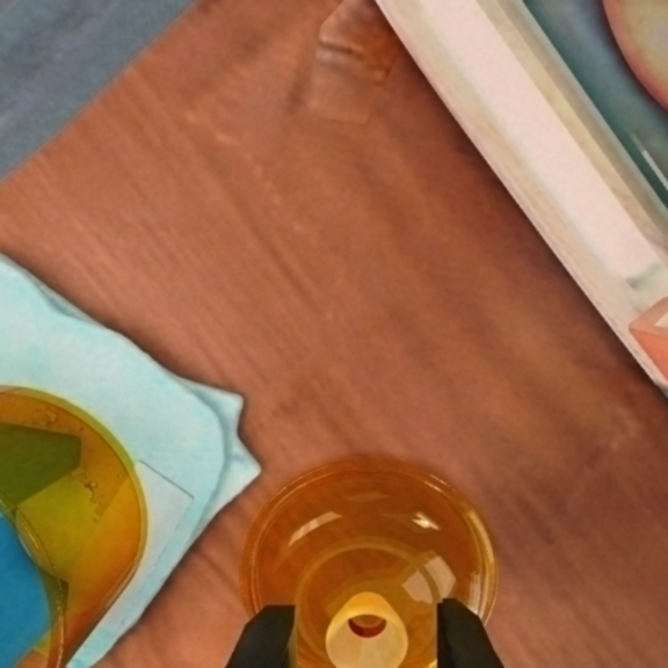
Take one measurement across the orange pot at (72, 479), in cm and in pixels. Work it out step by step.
True span ~ 7.2 cm
Edge pixels: (1, 385), (97, 623)
Span in the image = sqrt((97 - 1)**2 + (623 - 385)**2) = 257 px
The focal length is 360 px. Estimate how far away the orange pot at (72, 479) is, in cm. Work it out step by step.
Depth = focal length * true span / span in the image = 360 * 7.2 / 257 = 10.1 cm
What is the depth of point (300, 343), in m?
0.117
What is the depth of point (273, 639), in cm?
9.1
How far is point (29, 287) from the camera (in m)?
0.108
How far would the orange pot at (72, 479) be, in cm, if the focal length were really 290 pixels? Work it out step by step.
Depth = focal length * true span / span in the image = 290 * 7.2 / 257 = 8.1 cm
